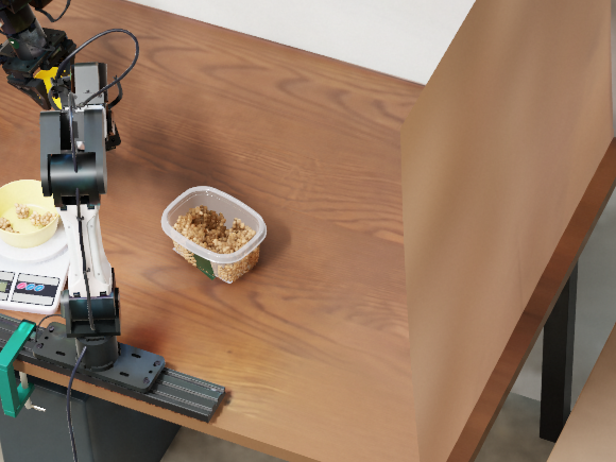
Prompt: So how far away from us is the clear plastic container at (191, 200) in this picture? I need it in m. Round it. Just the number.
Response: 4.5

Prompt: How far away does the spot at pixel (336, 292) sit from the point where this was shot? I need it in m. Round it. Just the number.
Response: 4.4

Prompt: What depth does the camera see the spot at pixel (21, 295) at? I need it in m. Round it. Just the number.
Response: 4.4

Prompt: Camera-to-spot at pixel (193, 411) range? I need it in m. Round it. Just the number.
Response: 4.2

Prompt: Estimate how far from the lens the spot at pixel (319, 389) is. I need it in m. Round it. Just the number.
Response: 4.3

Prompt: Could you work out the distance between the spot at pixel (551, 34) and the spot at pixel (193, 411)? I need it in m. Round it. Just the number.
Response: 0.8

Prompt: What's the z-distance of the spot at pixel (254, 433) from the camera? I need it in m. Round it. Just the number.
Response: 4.2

